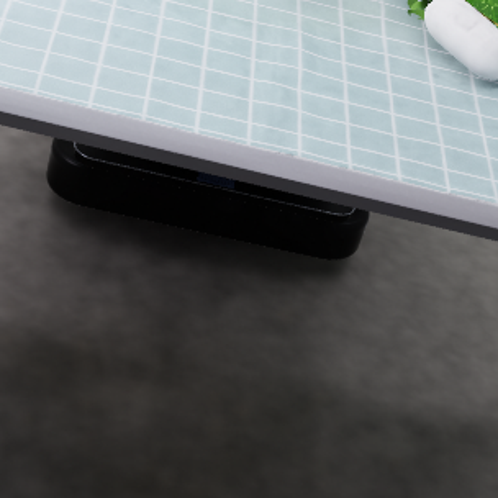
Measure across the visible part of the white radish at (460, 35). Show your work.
Real size ≈ 5.3 cm
Edges: (448, 50), (481, 13)
Size in the image = √((481 − 448)² + (50 − 13)²) = 50 px
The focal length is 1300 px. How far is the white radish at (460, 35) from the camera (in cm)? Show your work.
Depth = focal length × real size / size in the image = 1300 × 5.3 / 50 = 137.8 cm
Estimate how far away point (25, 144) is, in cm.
236.9
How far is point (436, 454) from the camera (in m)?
2.045
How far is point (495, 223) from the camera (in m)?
1.220
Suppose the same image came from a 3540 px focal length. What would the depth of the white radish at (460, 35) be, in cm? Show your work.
Depth = focal length × real size / size in the image = 3540 × 5.3 / 50 = 375.2 cm
